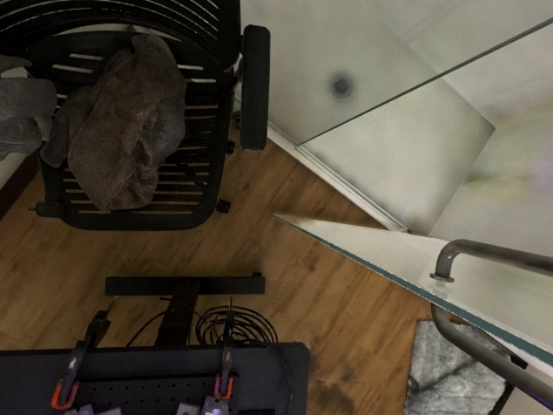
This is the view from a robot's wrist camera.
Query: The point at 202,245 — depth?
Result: 1.28 m
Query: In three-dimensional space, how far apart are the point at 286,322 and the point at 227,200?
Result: 0.61 m
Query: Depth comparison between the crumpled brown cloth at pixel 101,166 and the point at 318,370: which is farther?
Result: the point at 318,370
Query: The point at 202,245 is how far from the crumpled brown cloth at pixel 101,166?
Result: 0.66 m
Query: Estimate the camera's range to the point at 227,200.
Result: 1.29 m
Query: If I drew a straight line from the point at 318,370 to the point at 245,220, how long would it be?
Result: 0.78 m
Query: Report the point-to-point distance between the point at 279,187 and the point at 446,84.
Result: 0.96 m
